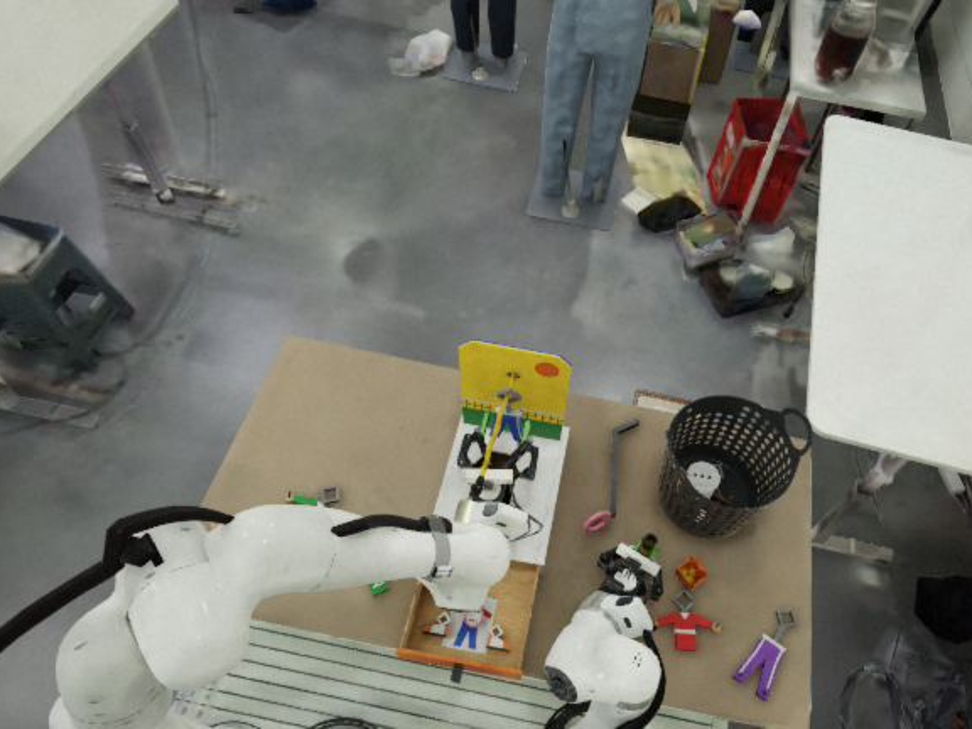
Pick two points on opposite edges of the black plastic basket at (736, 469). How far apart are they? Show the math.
True span ≈ 28.3 cm
Edge pixels: (718, 539), (745, 399)
Apparent span = √((745 − 718)² + (539 − 399)²) = 143 px
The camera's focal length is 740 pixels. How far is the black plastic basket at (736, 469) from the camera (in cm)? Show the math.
Distance from the camera = focal length × true span ÷ apparent span = 740 × 28.3 ÷ 143 = 146.4 cm
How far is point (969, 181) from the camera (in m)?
2.230
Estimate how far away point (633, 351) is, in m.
2.855
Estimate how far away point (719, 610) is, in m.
1.417
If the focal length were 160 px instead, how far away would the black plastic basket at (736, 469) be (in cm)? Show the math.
Distance from the camera = focal length × true span ÷ apparent span = 160 × 28.3 ÷ 143 = 31.7 cm
